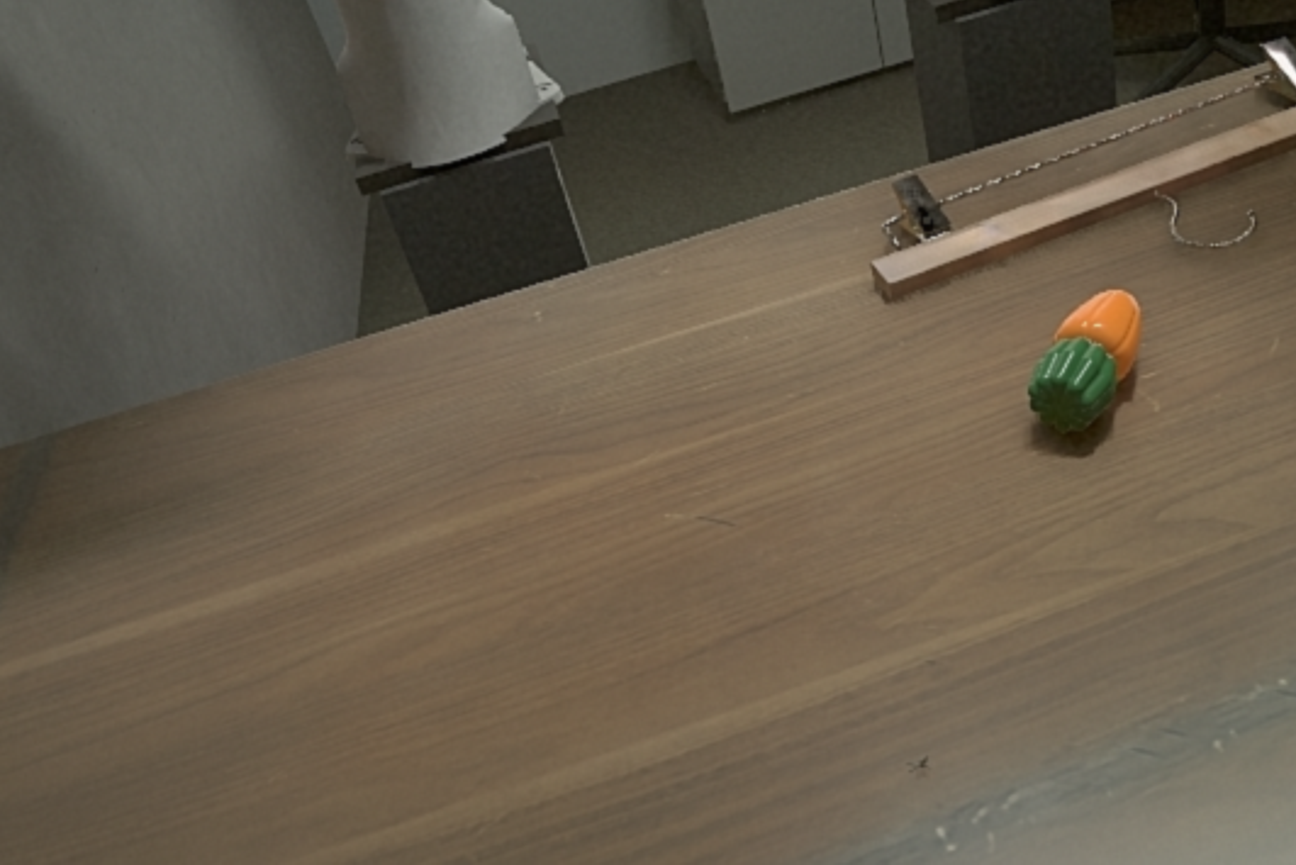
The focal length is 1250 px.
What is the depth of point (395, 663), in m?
0.562
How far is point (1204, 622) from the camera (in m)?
0.492
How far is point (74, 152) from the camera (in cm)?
151.7
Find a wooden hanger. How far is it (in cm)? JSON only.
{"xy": [1243, 149], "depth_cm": 76.3}
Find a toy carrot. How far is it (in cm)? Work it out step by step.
Position in the image: (1082, 395)
Edge pixels: (1055, 338), (1119, 380)
Size in pixels = sqrt((1119 - 1055)^2 + (380 - 338)^2) = 77 px
Real size ≈ 3.6 cm
Distance from the camera = focal length * real size / size in pixels = 1250 * 3.6 / 77 = 58.4 cm
